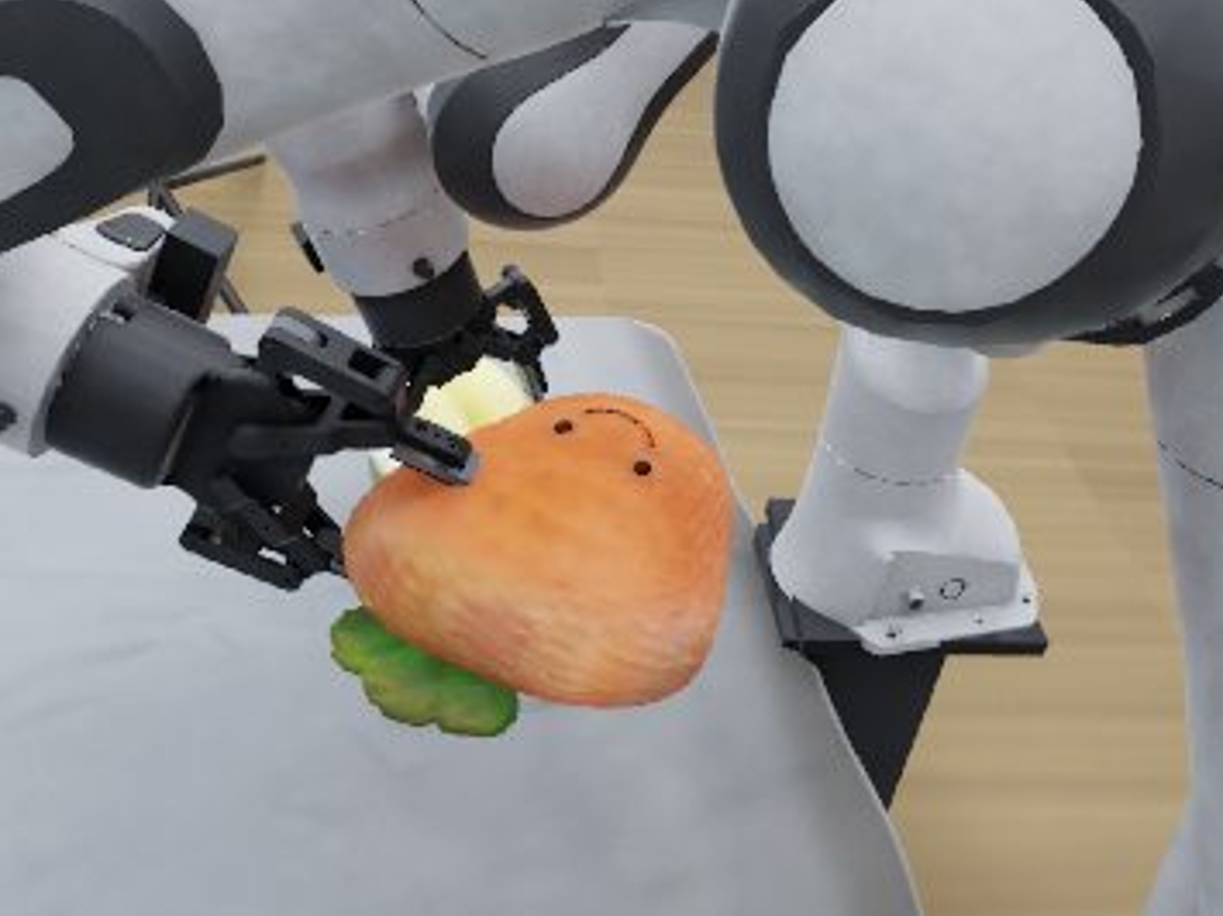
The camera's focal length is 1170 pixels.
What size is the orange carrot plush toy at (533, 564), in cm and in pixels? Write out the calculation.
Actual span ≈ 17.1 cm
Endpoints: (362, 600), (733, 523)
Span in pixels = √((733 - 362)² + (600 - 523)²) = 379 px
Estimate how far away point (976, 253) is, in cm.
21.7
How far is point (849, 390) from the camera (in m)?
0.853
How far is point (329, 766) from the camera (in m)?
0.786
